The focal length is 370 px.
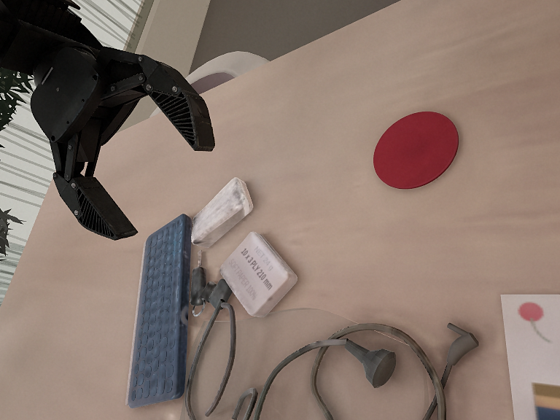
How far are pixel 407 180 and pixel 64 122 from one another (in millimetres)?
323

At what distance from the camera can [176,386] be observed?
47.6cm

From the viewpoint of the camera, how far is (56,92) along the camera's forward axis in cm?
30.4

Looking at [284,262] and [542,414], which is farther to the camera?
[284,262]

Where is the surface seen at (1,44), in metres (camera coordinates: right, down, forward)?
(-0.216, -0.129, 0.285)

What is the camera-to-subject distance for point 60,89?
0.302 m

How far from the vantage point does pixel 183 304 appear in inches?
21.05

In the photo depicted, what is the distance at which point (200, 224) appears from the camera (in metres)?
0.558

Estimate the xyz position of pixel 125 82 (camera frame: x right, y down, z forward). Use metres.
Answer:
(-0.125, -0.102, 0.295)

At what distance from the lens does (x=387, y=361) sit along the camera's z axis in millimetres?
305

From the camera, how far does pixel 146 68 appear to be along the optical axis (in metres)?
0.288

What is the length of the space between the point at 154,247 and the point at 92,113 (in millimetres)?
370

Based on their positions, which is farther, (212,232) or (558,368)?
(212,232)

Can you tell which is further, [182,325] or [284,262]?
[182,325]

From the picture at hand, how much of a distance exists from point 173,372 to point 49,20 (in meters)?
0.430

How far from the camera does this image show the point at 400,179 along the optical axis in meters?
0.385

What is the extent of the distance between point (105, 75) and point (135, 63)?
0.027 m
